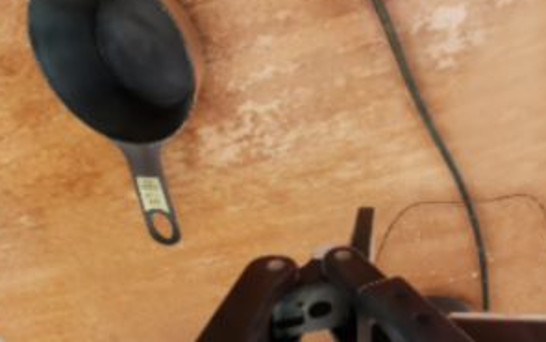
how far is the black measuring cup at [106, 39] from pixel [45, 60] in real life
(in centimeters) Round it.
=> 4 centimeters.
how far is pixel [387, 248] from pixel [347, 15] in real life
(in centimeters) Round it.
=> 17 centimeters.
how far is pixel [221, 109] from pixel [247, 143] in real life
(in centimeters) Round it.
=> 3 centimeters.
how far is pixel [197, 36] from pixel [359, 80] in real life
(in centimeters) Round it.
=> 10 centimeters.
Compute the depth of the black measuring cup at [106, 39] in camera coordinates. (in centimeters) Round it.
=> 28 centimeters.
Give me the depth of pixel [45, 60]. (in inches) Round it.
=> 10 inches.
